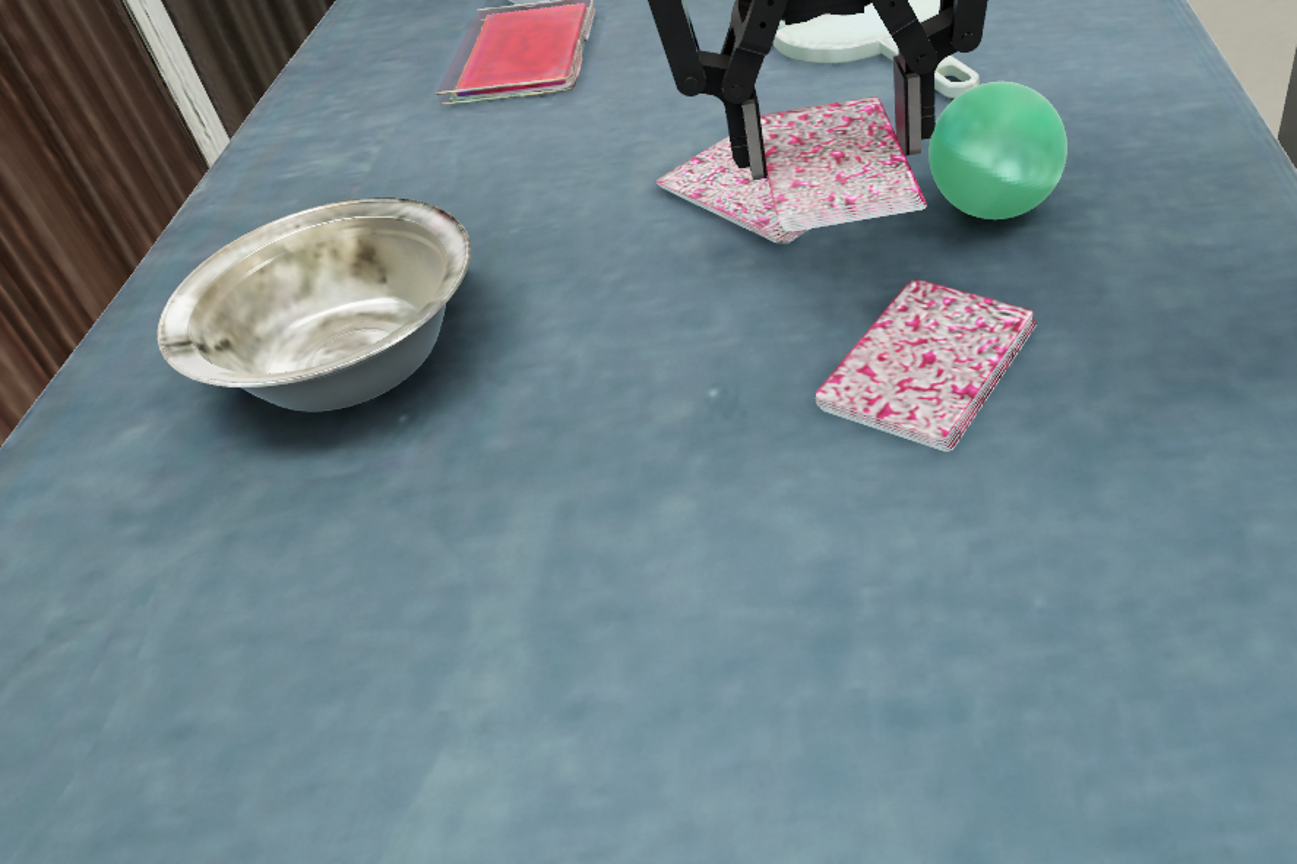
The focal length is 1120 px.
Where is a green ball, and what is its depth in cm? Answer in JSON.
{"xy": [977, 164], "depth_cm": 49.9}
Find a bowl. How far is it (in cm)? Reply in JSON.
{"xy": [237, 316], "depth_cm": 51.6}
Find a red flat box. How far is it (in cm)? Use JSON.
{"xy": [535, 60], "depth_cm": 72.0}
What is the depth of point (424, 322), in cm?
45.8
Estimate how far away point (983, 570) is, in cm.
38.3
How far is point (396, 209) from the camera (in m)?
0.533
